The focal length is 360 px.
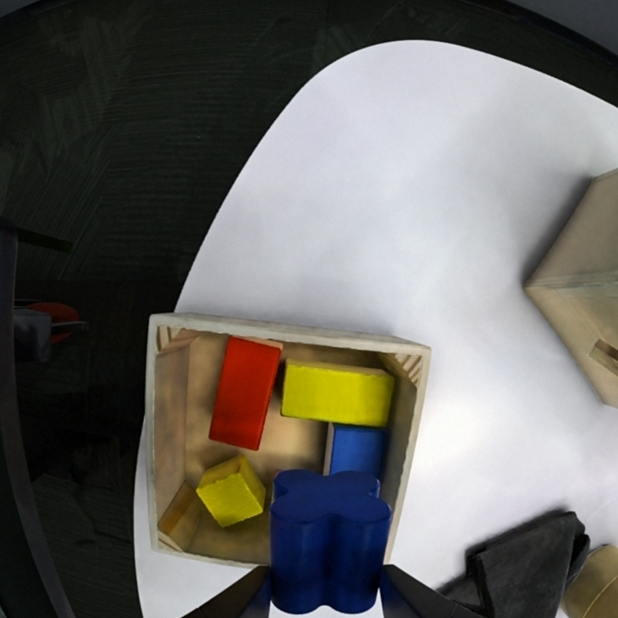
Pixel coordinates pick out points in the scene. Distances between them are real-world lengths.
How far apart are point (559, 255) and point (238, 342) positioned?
217mm

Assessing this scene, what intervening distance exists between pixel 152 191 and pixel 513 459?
41.55 inches

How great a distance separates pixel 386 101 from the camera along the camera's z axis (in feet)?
0.721

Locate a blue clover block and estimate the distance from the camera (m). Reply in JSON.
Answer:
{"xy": [345, 547], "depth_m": 0.086}

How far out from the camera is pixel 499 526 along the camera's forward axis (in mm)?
226

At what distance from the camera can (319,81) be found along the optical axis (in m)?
0.218

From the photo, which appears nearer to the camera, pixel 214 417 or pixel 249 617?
pixel 249 617

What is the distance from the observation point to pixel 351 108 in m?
0.219

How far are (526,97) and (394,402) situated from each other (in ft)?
0.873

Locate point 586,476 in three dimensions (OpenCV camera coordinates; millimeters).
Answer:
(247, 147, 229)

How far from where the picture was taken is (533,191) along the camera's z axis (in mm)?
225

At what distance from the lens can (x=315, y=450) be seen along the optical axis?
0.703ft

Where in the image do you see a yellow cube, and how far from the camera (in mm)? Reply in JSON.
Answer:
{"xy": [220, 493], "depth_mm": 184}

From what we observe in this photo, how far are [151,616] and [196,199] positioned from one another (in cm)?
96.1

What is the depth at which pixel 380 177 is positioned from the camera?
0.721 ft

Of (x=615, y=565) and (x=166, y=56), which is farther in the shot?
(x=166, y=56)

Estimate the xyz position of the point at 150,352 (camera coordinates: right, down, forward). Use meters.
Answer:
(-0.072, 0.019, 0.154)

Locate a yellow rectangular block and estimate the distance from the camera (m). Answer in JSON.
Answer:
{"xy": [308, 396], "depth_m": 0.187}

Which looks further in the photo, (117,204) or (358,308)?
(117,204)

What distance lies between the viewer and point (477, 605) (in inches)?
7.89

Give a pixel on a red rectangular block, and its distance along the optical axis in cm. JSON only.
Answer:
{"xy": [246, 409], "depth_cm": 18.5}
